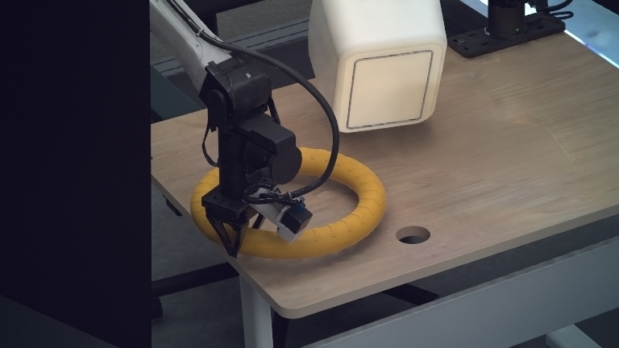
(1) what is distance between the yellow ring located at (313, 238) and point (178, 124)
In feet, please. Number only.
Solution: 1.6
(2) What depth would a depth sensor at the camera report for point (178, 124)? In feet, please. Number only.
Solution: 11.7
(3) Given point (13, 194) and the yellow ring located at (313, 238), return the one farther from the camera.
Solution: yellow ring located at (313, 238)
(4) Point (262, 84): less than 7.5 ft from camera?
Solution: no
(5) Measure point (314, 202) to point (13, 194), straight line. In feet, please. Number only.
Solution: 6.0
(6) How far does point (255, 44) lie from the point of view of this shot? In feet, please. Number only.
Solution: 16.6
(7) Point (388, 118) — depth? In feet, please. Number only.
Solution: 11.4
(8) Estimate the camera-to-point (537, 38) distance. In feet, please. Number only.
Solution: 12.4
